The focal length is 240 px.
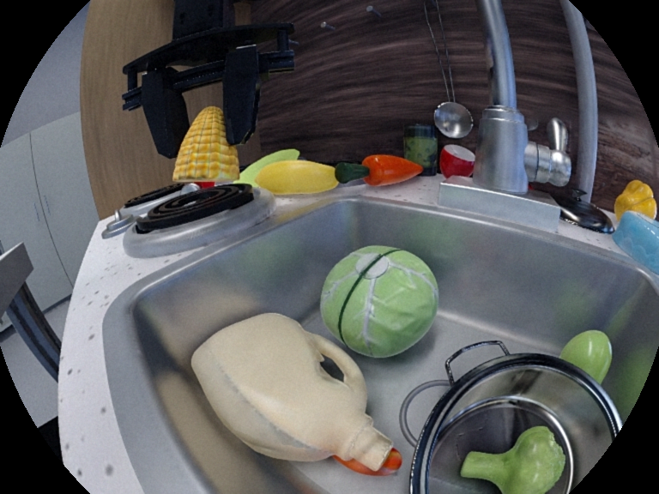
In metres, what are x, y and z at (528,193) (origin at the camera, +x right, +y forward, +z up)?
(0.147, 0.129, 0.040)

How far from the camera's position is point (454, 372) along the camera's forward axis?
0.349 ft

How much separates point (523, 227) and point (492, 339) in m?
0.073

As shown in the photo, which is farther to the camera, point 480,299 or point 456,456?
point 480,299

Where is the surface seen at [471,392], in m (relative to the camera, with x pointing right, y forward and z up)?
(0.059, 0.074, -0.061)

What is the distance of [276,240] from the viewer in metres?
0.138

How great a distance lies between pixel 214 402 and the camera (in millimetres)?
70

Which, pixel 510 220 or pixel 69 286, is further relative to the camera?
pixel 69 286

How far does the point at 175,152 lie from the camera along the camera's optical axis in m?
0.093

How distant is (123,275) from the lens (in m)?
0.100

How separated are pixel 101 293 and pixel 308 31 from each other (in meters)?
0.483

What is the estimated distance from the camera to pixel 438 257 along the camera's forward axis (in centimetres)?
14.6

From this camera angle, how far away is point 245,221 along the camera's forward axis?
0.472 ft

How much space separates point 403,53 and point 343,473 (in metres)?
0.418

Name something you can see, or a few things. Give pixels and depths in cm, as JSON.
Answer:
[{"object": "green can", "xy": [421, 154], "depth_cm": 25.9}, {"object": "green broccoli", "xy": [471, 463], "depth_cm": 5.1}, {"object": "black pan lid", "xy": [596, 219], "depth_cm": 10.0}, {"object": "faucet handle", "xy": [559, 164], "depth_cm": 9.9}, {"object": "tap spout", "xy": [506, 87], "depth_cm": 10.4}, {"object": "cream container", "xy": [272, 388], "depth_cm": 7.4}]

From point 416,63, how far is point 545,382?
36.0 cm

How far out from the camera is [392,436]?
0.081 meters

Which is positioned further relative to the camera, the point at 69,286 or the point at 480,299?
the point at 69,286
